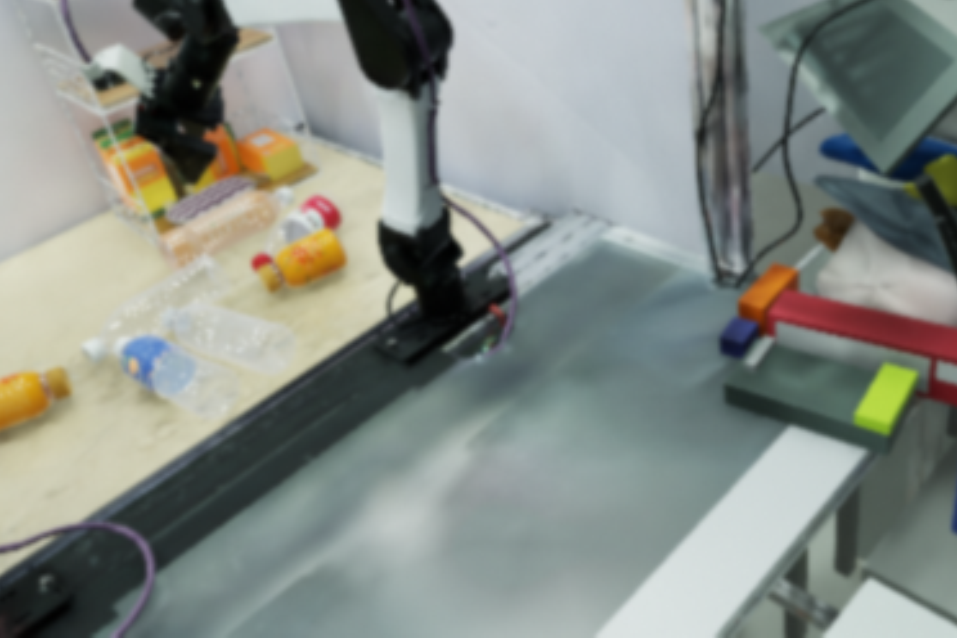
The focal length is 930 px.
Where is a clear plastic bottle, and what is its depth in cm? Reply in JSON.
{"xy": [168, 294], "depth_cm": 126.3}
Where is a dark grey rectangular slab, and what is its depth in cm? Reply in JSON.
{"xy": [775, 389], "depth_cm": 96.3}
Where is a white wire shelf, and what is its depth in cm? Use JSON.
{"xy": [101, 99], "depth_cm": 137.5}
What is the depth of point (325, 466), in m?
1.011
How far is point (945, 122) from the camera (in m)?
1.037
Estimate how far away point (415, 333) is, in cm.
116.6
